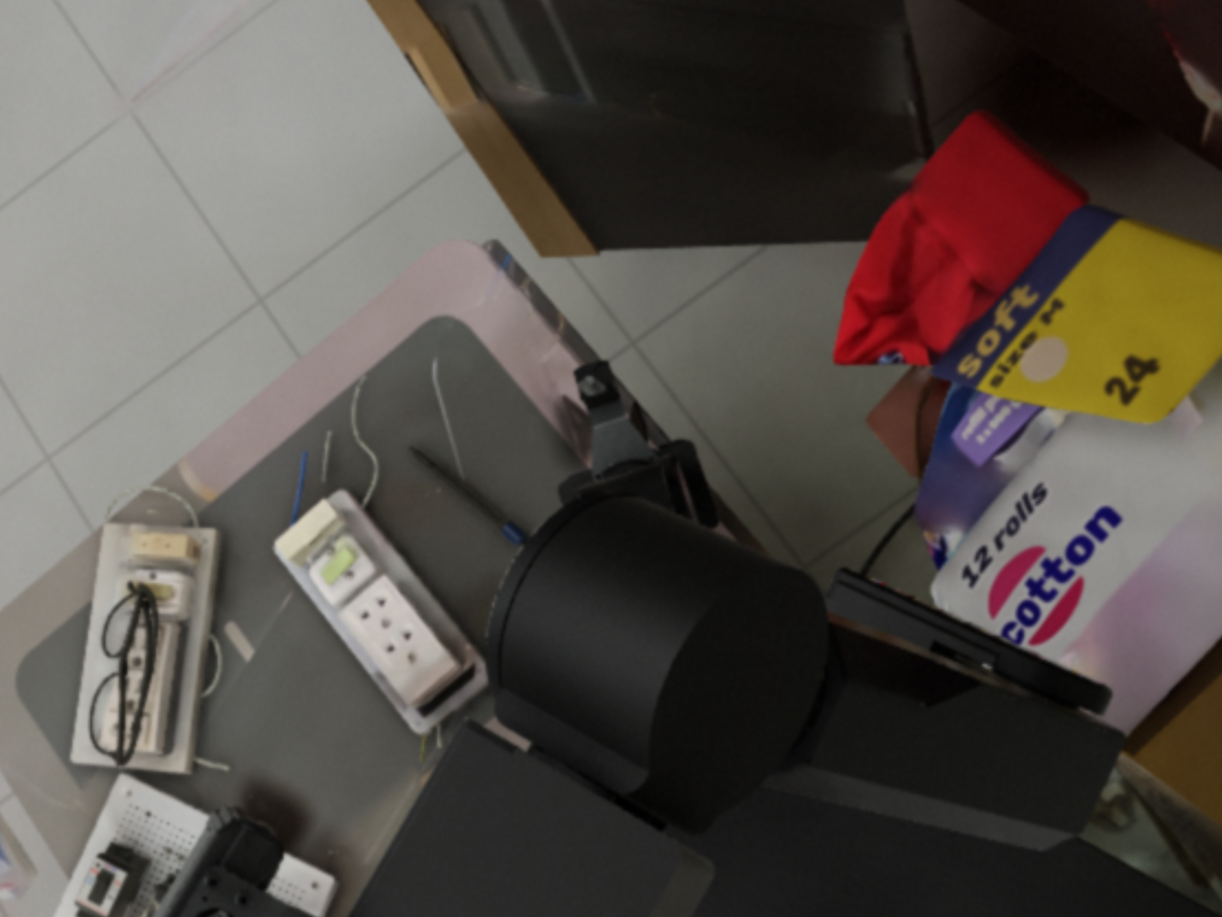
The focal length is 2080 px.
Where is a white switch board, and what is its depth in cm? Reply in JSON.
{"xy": [370, 575], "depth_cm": 162.8}
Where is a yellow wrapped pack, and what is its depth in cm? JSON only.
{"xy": [1119, 333], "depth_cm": 155.9}
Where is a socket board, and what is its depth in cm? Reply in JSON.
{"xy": [187, 601], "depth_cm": 167.4}
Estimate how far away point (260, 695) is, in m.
1.67
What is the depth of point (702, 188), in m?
2.07
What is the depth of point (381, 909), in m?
0.89
